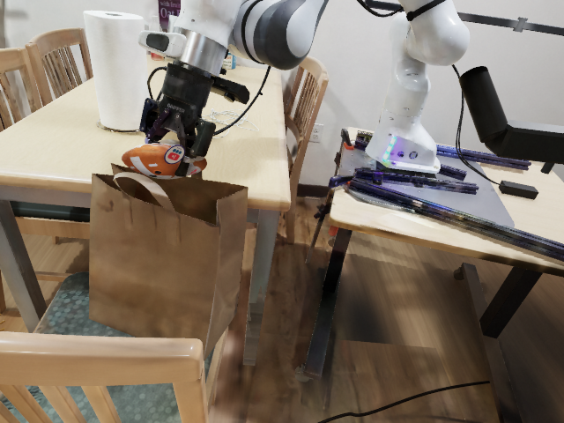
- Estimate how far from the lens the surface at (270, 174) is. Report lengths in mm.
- about 932 mm
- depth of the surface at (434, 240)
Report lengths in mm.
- about 855 mm
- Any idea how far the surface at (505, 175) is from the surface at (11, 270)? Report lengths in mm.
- about 1523 mm
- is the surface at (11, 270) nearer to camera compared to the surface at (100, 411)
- no
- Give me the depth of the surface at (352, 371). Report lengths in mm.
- about 1352 mm
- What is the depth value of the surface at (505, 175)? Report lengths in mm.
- about 1232 mm
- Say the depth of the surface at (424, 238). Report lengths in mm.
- about 856 mm
